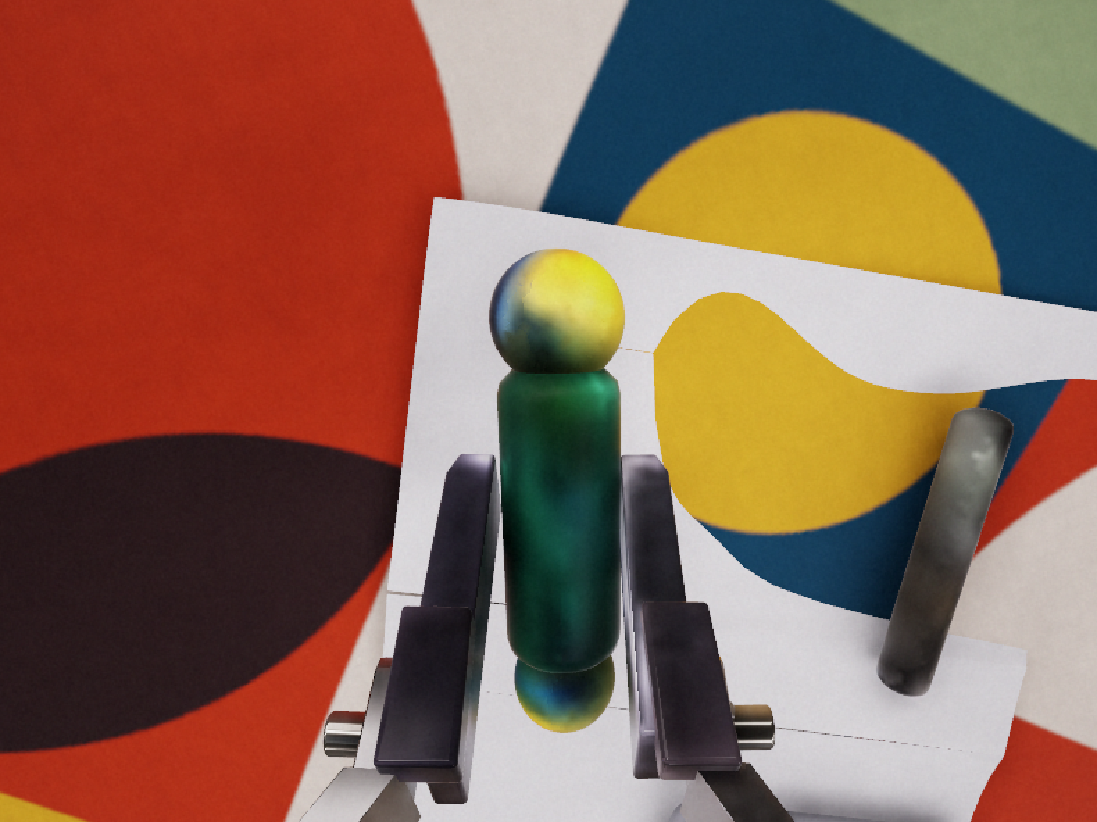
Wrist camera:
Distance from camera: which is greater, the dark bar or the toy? The dark bar.
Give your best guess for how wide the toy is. 2.3 cm.
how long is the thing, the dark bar 8.9 cm.
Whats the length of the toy 9.4 cm.
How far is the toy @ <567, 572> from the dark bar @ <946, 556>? 12.7 cm.
